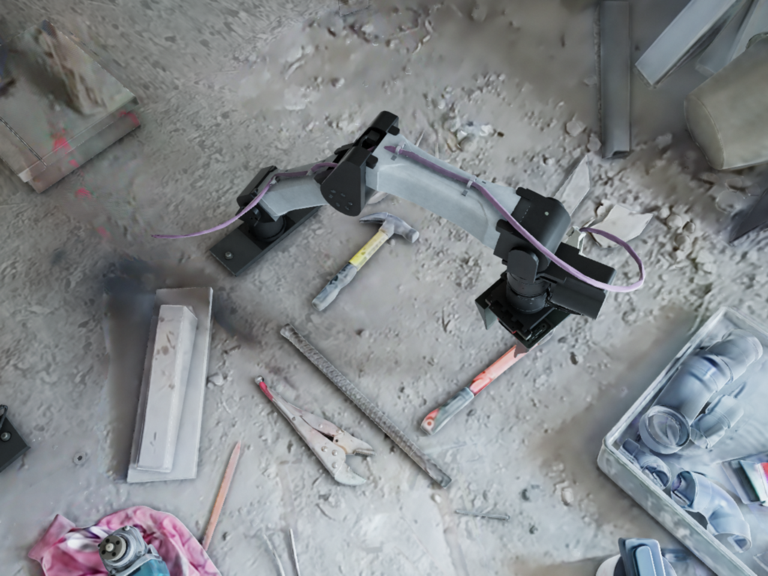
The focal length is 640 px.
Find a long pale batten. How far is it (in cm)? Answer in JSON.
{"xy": [662, 61], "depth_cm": 125.9}
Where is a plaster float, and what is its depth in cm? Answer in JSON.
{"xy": [177, 433], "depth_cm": 97.6}
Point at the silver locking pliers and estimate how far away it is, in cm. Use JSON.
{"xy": [339, 449], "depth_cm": 95.7}
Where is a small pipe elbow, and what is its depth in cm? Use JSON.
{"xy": [723, 527], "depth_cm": 82.6}
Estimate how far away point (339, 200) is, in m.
0.83
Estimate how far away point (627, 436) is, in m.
0.95
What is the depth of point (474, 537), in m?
0.91
